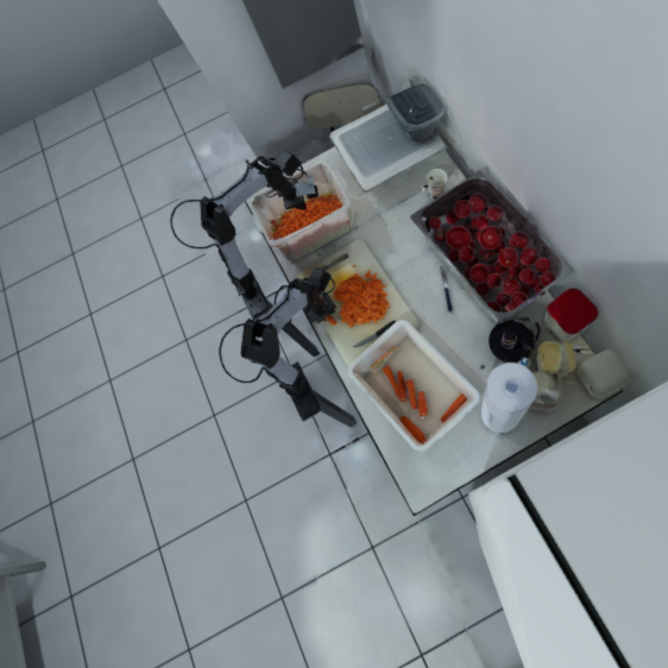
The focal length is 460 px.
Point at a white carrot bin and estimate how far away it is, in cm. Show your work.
Position in the image: (424, 361)
Edges: (373, 342), (452, 427)
Apparent span = sqrt((452 - 373)**2 + (427 - 342)**2) = 116 px
True span ~ 39.9 cm
Depth = focal length * true span / apparent span = 460 * 39.9 / 116 = 158.2 cm
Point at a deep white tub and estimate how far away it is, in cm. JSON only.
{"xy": [308, 243], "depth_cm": 181.4}
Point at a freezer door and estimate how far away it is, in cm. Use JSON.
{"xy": [550, 623], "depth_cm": 56.6}
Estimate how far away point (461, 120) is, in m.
1.742
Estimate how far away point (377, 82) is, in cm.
245.0
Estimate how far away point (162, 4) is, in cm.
162.9
